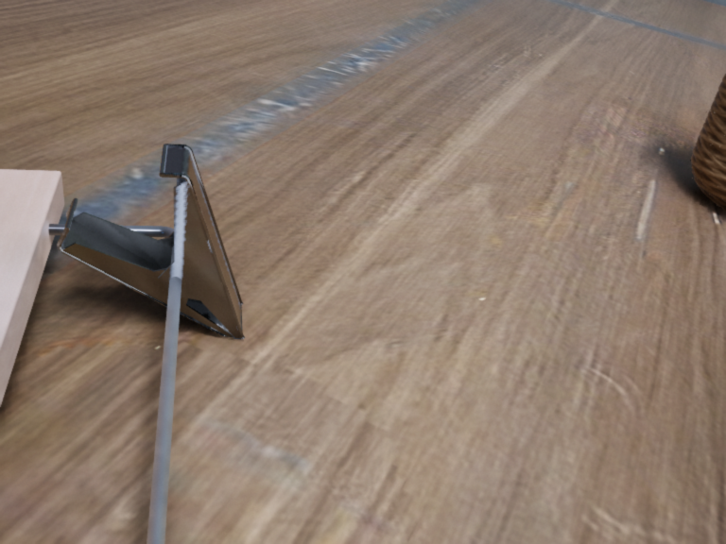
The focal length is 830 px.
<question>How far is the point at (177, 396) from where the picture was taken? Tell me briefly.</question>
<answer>It's about 194 mm away.</answer>
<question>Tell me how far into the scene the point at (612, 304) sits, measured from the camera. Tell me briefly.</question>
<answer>About 271 mm from the camera.</answer>
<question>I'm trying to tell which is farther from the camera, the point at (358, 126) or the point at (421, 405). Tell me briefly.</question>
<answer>That's the point at (358, 126).</answer>
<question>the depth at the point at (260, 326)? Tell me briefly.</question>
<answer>Somewhere near 224 mm.</answer>
